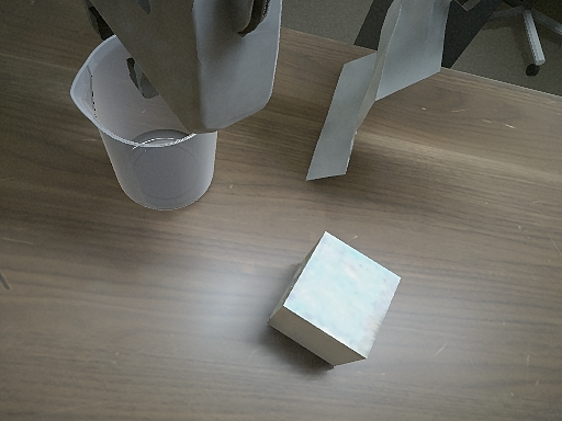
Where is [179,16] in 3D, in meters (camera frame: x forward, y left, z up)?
(0.109, 0.028, 0.054)

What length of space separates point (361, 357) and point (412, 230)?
0.439ft

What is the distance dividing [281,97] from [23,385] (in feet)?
0.899

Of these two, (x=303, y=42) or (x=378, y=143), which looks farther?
(x=303, y=42)

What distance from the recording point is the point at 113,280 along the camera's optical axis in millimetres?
248

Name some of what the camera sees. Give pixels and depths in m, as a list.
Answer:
- white folded sheet [415,37]: 0.216 m
- white cube [324,309]: 0.211 m

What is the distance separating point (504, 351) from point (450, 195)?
0.127 m

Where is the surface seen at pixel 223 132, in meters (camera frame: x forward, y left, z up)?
(0.314, 0.046, 0.063)

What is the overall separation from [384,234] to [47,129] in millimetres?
263

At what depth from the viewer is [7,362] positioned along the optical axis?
21.7cm

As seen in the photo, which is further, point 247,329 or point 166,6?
point 247,329

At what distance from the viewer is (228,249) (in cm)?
27.2

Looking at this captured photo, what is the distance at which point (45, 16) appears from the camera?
1.075ft

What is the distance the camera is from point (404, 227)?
0.309m

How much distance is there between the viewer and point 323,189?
309 millimetres

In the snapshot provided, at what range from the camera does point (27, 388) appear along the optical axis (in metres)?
0.214

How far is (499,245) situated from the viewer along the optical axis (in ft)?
1.052

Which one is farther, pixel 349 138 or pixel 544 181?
pixel 544 181
